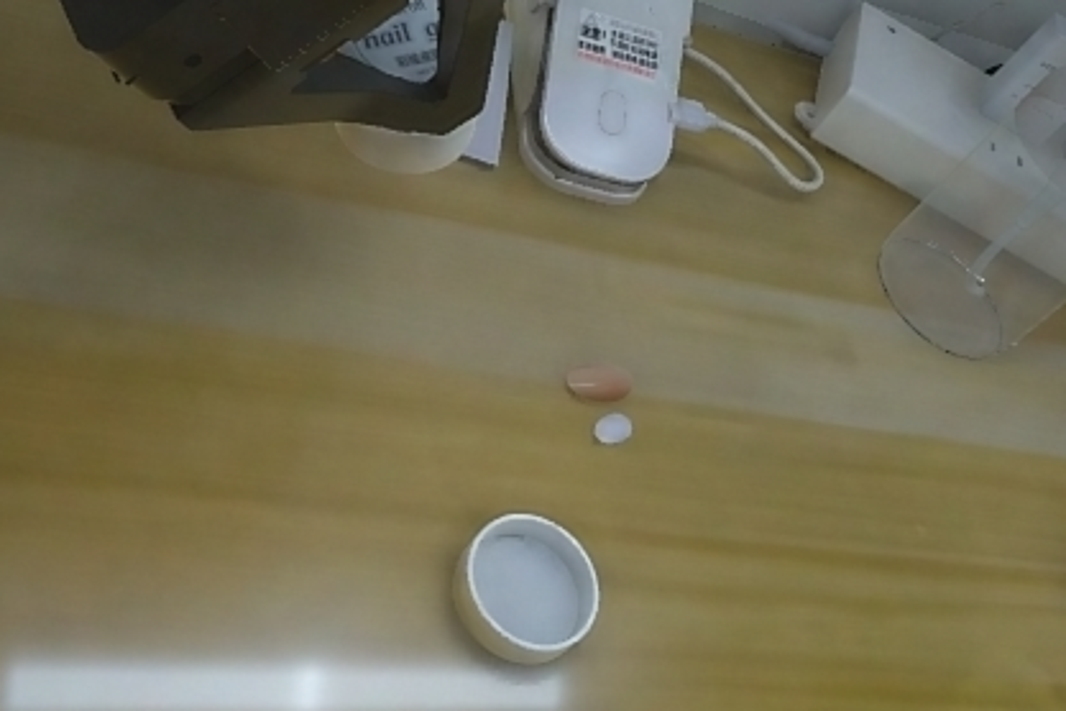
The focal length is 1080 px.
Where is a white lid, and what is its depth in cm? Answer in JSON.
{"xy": [527, 576], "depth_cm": 25.8}
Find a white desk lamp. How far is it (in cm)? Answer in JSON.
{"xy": [607, 42], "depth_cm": 34.8}
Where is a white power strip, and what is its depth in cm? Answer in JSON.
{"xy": [870, 106], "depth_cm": 40.7}
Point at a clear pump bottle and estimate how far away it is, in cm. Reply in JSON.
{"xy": [1013, 203], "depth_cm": 34.1}
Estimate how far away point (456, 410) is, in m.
0.283
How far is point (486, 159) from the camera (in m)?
0.338
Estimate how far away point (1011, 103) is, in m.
0.424
